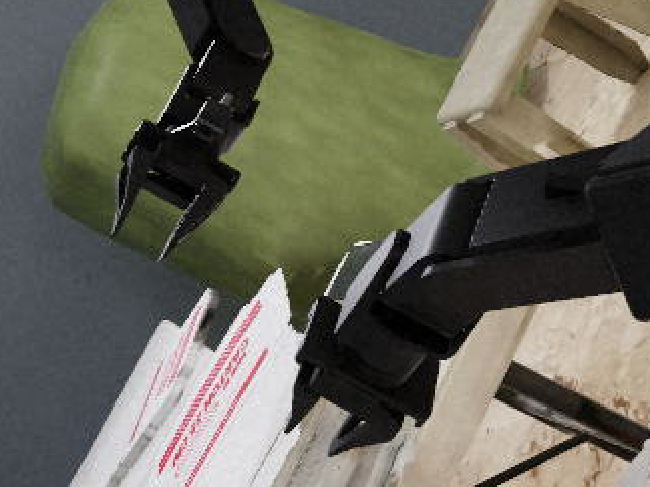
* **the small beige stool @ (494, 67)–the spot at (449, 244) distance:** 1.92 meters
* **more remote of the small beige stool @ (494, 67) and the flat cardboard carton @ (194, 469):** the small beige stool
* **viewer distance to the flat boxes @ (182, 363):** 2.39 meters
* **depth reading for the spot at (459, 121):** 2.71 meters
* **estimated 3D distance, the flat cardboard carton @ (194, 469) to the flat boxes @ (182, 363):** 1.08 meters
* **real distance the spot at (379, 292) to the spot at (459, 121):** 2.00 meters
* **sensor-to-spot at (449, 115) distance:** 2.72 meters
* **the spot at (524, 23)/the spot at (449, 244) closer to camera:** the spot at (449, 244)
